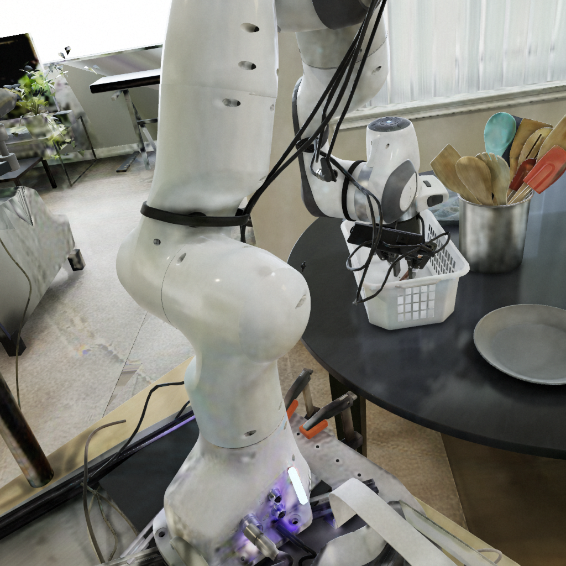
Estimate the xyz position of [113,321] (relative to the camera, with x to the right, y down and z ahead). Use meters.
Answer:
(-0.825, 0.190, 2.506)

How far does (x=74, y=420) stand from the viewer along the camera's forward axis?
1976 millimetres

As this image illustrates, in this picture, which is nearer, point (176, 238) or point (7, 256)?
point (176, 238)

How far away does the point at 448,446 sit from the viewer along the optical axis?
1625mm

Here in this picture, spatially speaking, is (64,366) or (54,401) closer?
(54,401)

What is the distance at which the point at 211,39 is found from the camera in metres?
0.43

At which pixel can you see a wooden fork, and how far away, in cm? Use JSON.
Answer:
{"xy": [499, 192], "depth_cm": 95.9}

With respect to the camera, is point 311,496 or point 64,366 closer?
point 311,496

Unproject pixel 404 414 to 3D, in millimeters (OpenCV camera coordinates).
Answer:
(190, 205, 805)

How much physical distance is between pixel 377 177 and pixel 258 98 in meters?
0.38

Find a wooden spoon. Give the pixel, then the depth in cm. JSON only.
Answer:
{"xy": [473, 180], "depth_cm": 94.5}

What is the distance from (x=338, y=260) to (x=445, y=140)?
33.94 inches

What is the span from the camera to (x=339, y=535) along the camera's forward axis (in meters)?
0.66

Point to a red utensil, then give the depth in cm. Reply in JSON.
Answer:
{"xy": [543, 175], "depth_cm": 98.3}

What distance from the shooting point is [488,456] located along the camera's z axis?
1.57 metres

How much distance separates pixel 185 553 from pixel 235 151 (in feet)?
1.53

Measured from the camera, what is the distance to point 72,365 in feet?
7.43

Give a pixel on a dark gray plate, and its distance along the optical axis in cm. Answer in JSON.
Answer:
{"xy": [539, 330], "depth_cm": 90.0}

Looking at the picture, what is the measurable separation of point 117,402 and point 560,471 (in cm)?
155.4

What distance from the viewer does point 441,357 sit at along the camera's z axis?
0.89 metres

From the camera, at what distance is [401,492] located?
697 mm
